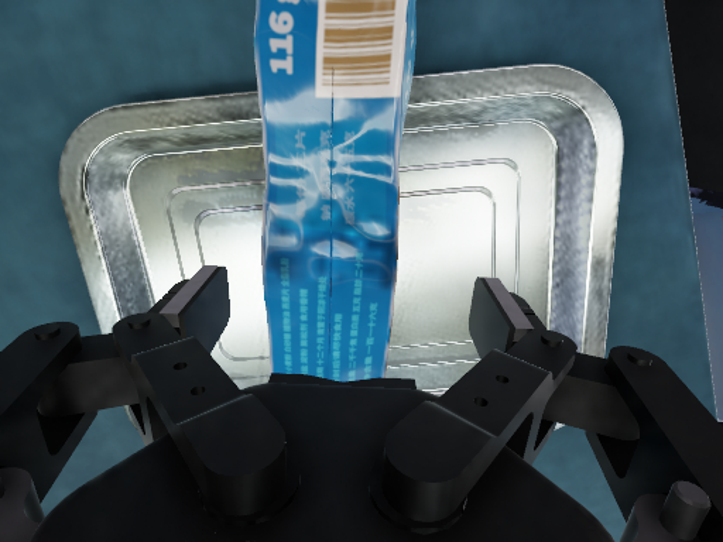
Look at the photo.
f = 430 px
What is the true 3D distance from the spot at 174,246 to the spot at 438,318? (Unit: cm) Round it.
14

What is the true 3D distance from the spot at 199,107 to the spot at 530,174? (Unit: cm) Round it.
15

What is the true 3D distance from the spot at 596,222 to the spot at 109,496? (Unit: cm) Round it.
20

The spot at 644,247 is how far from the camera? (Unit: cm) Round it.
22

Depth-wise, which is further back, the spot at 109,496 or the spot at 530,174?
spot at 530,174

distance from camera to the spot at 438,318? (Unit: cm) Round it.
23

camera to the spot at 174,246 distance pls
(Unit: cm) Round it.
22

